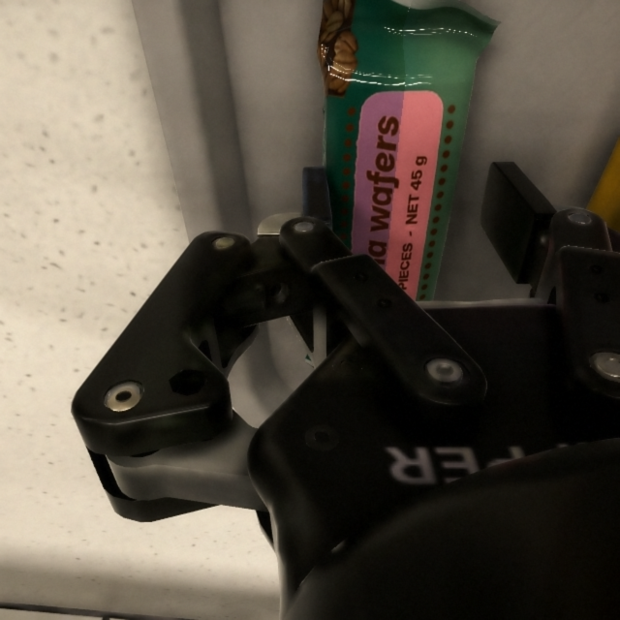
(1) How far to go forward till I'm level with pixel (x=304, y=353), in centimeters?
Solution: 0.9 centimeters
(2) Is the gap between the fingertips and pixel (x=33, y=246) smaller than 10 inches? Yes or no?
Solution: yes
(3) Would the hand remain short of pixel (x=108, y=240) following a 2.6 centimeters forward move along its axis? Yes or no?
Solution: no
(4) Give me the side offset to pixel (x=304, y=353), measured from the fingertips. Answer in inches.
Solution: left: 1.3 inches
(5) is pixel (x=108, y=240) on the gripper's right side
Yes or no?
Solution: no
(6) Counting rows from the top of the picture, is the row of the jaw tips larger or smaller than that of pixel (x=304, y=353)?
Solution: smaller
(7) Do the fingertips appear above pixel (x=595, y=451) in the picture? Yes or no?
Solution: yes
